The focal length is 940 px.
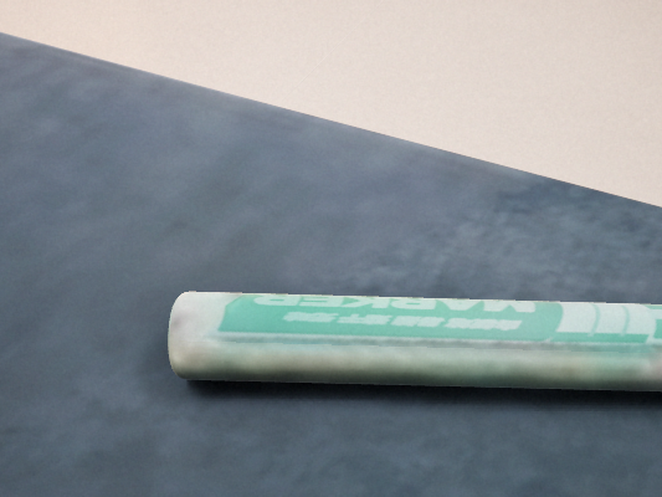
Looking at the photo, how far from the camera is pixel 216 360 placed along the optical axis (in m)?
0.176

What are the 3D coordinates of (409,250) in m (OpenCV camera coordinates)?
(0.018, 0.000, 0.214)

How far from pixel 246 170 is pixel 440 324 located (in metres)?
0.085

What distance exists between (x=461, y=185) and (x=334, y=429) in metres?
0.079

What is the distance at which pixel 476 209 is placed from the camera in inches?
8.80

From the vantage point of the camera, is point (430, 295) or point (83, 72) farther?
point (83, 72)

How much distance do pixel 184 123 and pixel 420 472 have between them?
0.128 meters

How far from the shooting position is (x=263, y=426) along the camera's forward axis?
0.178 meters

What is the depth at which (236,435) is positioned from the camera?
0.177 m

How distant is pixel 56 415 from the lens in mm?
182

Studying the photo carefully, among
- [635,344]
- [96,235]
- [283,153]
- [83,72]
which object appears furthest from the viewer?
[83,72]

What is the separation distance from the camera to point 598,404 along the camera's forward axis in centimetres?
17.9

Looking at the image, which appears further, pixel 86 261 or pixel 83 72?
pixel 83 72

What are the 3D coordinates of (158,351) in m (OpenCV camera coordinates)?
(-0.036, 0.021, 0.194)

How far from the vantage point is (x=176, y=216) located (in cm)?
22.6

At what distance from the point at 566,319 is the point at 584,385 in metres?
0.013

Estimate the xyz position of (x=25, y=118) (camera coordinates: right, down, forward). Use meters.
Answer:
(-0.086, -0.036, 0.262)

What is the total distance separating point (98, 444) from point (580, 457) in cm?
8.9

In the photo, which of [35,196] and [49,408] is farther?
[35,196]

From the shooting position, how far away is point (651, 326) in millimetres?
170

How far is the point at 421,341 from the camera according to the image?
6.76 inches

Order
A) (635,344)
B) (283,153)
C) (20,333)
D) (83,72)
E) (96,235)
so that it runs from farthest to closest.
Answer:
(83,72), (283,153), (96,235), (20,333), (635,344)

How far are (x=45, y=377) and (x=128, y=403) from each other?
2.0cm
